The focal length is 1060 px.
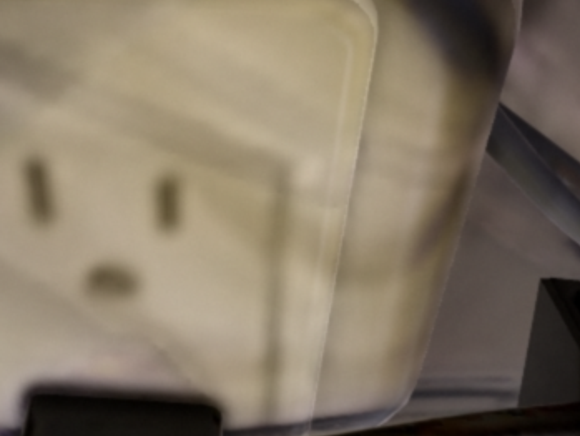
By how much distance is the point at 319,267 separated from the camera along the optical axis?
11.1 cm

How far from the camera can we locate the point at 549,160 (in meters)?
0.127

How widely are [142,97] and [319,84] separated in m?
0.016

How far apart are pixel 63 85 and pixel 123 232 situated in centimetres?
1.9

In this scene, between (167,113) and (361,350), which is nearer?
(167,113)

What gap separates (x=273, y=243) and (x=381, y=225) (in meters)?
0.012

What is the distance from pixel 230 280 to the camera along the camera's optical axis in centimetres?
11.3

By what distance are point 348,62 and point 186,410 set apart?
0.177 ft

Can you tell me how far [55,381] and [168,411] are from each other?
0.56 inches

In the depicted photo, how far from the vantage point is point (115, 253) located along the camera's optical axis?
11.0 centimetres

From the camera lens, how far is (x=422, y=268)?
118 mm

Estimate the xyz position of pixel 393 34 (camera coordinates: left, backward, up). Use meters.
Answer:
(-0.009, -0.095, 0.016)

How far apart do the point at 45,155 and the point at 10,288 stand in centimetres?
2.1

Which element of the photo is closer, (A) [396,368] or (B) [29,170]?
(B) [29,170]

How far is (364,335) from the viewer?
0.410ft

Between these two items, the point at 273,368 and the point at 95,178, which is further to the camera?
the point at 273,368

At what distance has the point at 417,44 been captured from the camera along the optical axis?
0.096 m

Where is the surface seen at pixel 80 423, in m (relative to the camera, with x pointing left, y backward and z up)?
(0.025, -0.126, -0.025)

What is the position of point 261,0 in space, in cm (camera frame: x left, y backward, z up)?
(0.2, -8.9, 1.8)

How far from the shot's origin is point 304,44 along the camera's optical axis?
91 mm

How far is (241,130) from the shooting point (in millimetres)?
98
